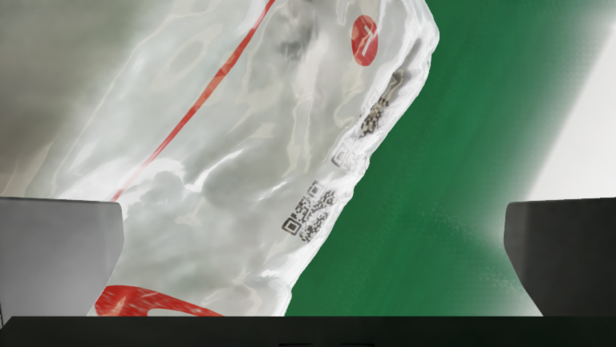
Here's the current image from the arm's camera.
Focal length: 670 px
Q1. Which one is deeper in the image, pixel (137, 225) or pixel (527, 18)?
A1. pixel (527, 18)

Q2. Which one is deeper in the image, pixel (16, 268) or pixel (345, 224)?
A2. pixel (345, 224)

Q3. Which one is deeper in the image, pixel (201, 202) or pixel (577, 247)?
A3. pixel (201, 202)

